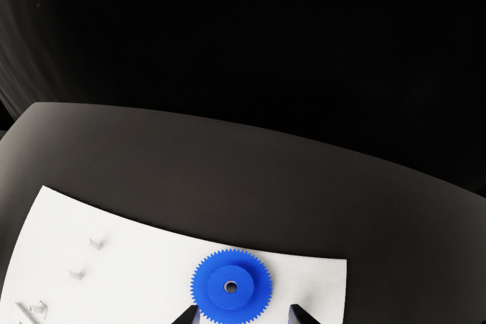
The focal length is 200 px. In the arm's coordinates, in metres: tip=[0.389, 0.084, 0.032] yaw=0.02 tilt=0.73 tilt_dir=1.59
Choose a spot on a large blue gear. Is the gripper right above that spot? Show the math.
Large blue gear: pixel (238, 309)
Spot straight below the gripper: (243, 309)
Offset right in the picture: about -0.004 m
Offset up in the picture: about 0.000 m
Picture right, in the arm's axes = (cos(yaw), sin(yaw)) = (cos(0.02), sin(0.02)) = (1.000, 0.020)
Picture up, in the arm's axes = (-sin(yaw), cos(yaw)) = (-0.020, 1.000)
Move = offset right * picture right + offset up * picture up = -0.004 * (1.000, 0.020) + 0.000 * (-0.020, 1.000) = (-0.004, 0.000) m
Goal = tip + move = (0.389, 0.084) + (-0.004, 0.000) = (0.385, 0.084) m
Length of the move = sqrt((-0.004)^2 + 0.000^2) = 0.004 m
Lined up (within 0.02 m)? 0.004 < 0.02, so yes
